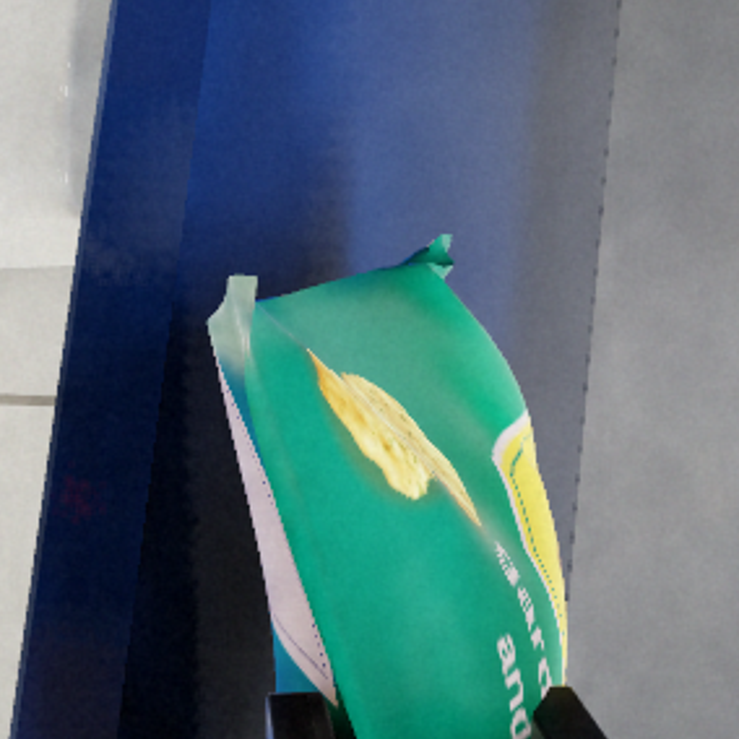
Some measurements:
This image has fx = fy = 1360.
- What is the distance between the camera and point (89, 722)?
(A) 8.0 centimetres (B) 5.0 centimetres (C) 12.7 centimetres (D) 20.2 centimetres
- D
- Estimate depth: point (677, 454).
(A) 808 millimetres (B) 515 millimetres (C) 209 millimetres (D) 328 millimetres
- B
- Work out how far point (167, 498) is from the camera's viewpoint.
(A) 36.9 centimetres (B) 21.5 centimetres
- B
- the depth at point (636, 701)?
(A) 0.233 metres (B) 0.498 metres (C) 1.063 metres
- B
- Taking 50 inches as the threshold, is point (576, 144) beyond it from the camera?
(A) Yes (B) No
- B
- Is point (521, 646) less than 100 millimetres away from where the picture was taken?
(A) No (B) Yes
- A
